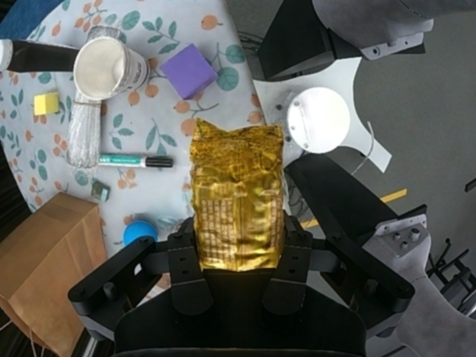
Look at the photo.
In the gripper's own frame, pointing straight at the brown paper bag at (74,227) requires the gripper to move down.
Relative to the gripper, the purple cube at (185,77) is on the left.
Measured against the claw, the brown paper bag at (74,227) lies left.
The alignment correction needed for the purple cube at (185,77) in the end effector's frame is 66 mm left and 131 mm up.
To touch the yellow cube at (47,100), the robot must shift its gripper 329 mm left, 142 mm up and 122 mm forward.
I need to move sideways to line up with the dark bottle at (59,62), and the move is 264 mm left.
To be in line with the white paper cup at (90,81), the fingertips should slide 189 mm left.
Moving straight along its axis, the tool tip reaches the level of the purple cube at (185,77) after 109 mm.
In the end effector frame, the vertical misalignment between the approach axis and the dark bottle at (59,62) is 187 mm up.
